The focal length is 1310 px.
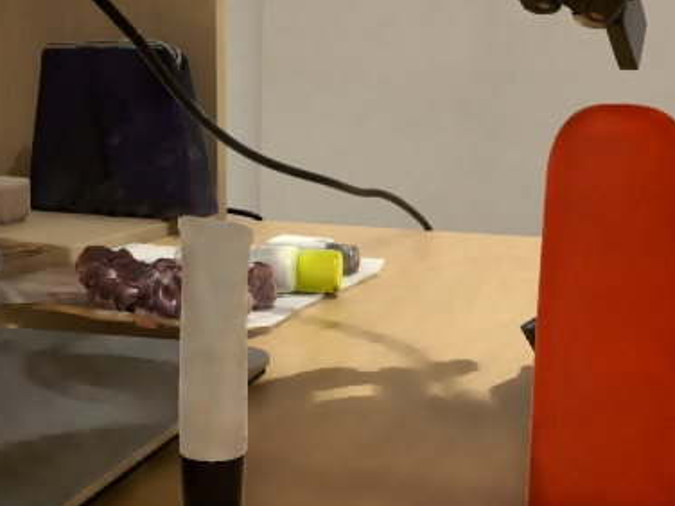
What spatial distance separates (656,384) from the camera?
35.1cm

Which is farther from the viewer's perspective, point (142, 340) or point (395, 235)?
point (395, 235)

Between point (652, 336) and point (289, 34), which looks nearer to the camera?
point (652, 336)

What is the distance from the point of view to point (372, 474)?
401 millimetres

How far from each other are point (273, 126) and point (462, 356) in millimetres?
1258

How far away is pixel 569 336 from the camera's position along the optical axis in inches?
13.89

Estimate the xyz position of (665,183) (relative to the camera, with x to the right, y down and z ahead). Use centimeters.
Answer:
(8.7, -1.8, 34.4)

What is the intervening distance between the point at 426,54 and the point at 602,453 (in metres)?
1.399

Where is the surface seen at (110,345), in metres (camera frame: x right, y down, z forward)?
(-0.093, 0.038, 0.538)

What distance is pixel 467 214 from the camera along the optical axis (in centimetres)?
173.1

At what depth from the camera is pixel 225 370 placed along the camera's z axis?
33.8 centimetres

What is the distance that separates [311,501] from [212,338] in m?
0.067

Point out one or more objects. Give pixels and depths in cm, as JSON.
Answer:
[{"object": "white tube", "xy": [203, 350], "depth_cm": 33.9}, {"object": "white paper sheet", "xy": [27, 289], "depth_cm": 68.4}, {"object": "red-orange case", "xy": [641, 332], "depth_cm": 35.0}]

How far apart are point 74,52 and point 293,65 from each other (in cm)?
84.9

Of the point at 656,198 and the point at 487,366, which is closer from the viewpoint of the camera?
the point at 656,198

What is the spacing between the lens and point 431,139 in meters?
1.731

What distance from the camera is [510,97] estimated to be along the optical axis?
169.3 cm

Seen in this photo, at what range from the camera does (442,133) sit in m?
1.726
